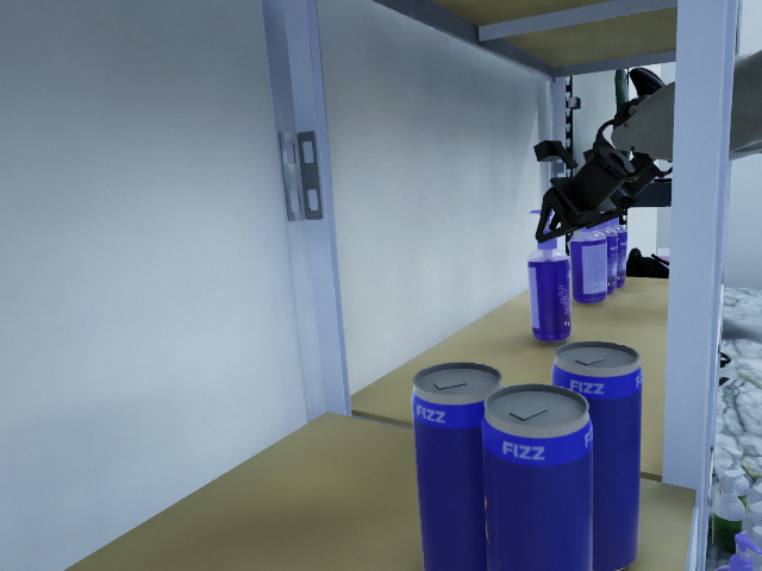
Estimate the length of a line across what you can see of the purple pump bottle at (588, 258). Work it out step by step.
Real size ≈ 14.0 cm
Edge pixels: (588, 232), (588, 303)
Size in pixels = 303 − 232 = 71 px
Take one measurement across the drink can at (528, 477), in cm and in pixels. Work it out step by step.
Real size ≈ 5.5 cm
Edge pixels: (483, 477), (592, 477)
Size in pixels = 592 − 483 = 109 px
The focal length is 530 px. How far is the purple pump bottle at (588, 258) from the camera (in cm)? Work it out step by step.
Distance = focal length × real size / size in pixels = 530 × 14.0 / 71 = 104.5 cm
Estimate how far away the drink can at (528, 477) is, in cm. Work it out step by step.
Distance = focal length × real size / size in pixels = 530 × 5.5 / 109 = 26.7 cm
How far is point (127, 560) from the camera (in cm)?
38.5
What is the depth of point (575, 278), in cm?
104.8
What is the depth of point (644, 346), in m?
0.788
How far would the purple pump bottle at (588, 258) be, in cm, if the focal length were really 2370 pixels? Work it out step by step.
Distance = focal length × real size / size in pixels = 2370 × 14.0 / 71 = 467.3 cm
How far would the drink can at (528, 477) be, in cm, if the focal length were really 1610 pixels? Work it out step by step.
Distance = focal length × real size / size in pixels = 1610 × 5.5 / 109 = 81.2 cm
